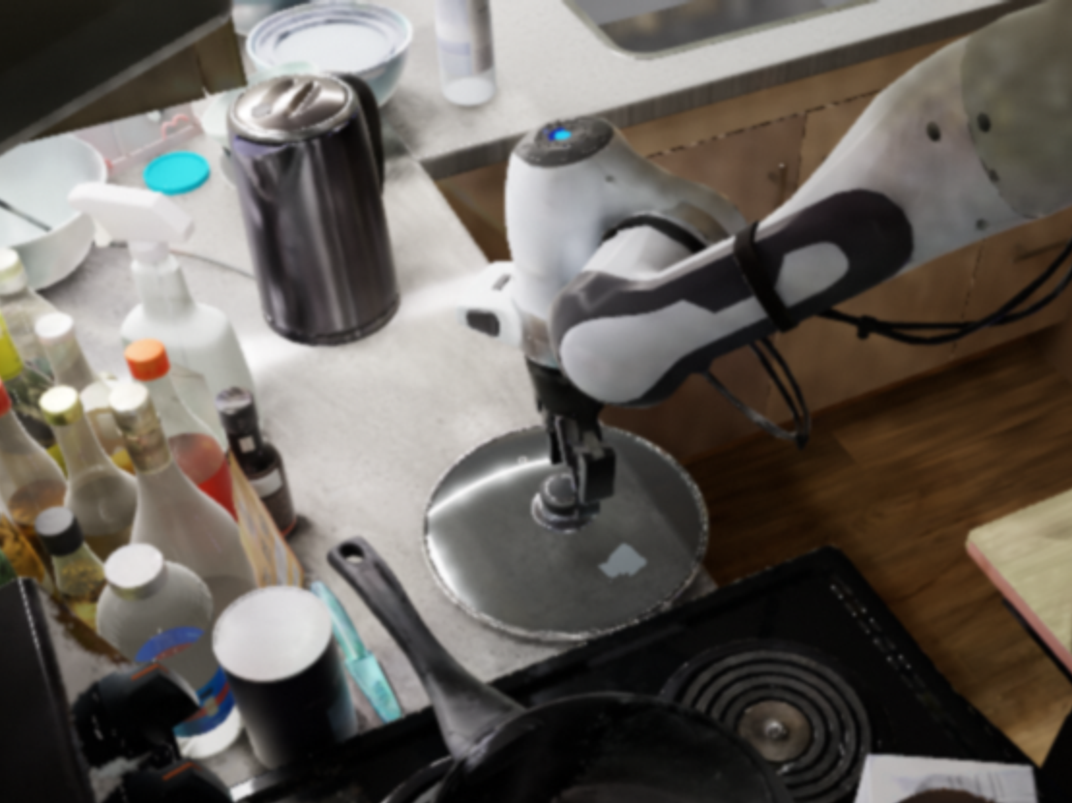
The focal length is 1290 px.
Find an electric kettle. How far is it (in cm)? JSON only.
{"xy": [333, 213], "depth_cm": 125.0}
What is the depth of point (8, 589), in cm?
72.3
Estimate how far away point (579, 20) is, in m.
1.800
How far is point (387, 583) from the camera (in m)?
0.963
